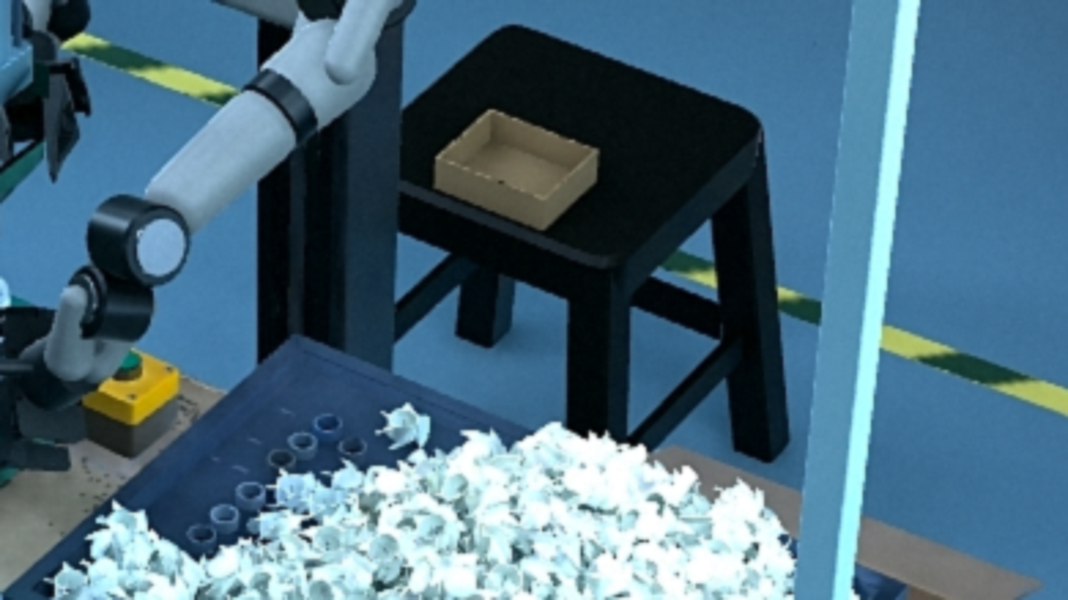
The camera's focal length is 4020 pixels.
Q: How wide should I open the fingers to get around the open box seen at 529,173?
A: 0.14 m
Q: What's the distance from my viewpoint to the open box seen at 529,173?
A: 4.12 m
